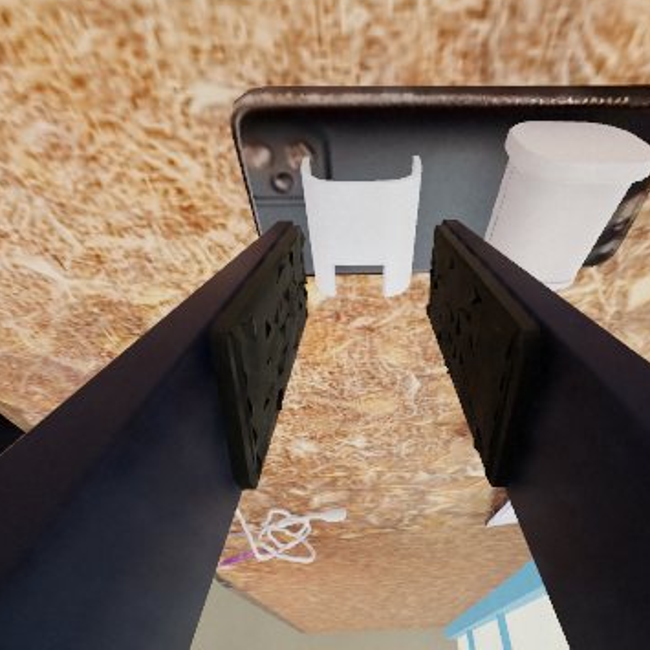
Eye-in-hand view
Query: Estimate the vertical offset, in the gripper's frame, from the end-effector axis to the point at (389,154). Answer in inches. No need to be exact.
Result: up: 1
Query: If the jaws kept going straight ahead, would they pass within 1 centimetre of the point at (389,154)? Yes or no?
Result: No
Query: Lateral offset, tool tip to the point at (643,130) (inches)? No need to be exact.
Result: right: 4
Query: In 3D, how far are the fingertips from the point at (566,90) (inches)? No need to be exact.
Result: 4
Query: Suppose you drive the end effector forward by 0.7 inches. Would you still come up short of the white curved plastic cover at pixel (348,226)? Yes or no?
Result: Yes
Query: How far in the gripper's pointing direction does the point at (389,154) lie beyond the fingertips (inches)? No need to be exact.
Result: 2
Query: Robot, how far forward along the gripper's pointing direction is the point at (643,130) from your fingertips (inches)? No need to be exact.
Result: 2
